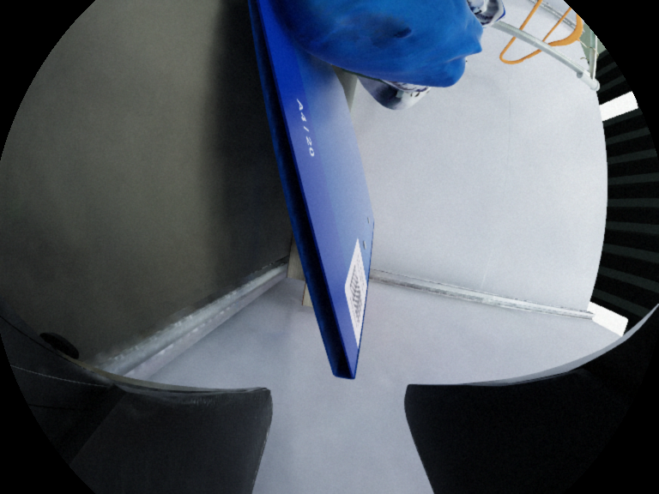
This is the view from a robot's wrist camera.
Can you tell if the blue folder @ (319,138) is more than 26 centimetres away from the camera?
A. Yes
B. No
B.
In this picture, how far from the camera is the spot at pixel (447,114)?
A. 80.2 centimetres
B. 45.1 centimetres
B.
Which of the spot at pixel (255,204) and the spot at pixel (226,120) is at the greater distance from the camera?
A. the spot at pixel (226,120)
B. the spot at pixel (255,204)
B.
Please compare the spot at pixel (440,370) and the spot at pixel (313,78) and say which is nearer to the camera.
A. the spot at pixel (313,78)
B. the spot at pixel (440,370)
A.
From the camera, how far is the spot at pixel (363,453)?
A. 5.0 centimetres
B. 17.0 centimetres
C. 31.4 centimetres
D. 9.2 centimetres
D.
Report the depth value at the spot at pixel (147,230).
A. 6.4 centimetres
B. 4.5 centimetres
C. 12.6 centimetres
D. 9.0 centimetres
A.
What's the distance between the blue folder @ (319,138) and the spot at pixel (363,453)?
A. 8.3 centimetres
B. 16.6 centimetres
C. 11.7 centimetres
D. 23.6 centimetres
B.
